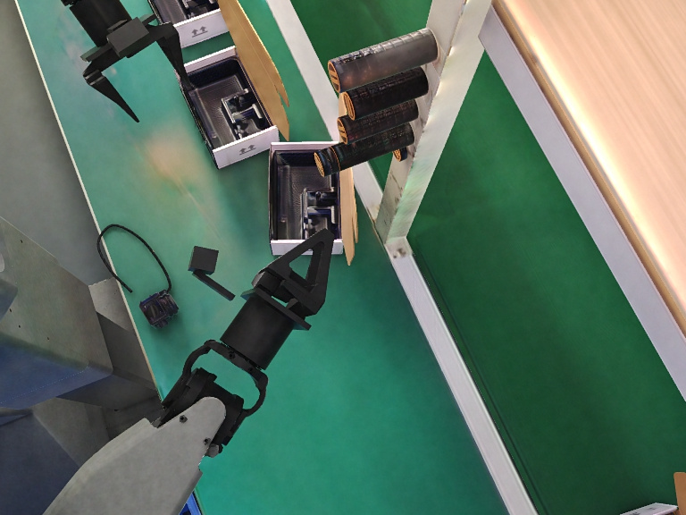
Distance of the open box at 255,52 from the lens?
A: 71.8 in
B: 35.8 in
B
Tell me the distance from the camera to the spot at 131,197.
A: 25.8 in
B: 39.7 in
B
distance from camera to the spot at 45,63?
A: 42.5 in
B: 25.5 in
A
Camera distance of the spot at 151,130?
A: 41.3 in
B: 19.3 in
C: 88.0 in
A
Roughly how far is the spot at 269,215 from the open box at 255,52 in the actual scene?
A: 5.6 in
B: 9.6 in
B
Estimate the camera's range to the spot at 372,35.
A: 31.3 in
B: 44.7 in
B
